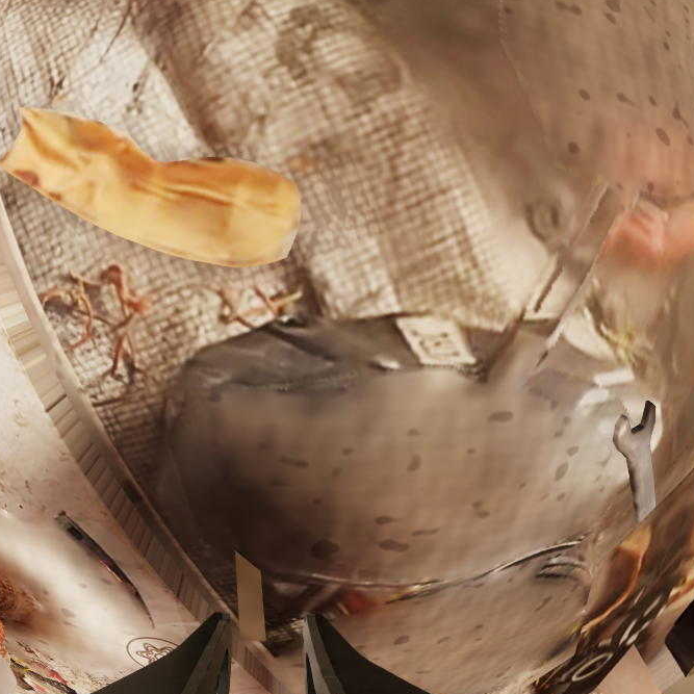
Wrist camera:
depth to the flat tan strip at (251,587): 5.6 inches
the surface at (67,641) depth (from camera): 5.0 inches
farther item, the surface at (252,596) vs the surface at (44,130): the surface at (252,596)
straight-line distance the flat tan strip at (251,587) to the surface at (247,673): 2.3 inches
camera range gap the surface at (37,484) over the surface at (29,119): 1.0 inches
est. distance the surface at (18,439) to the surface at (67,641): 4.9 inches
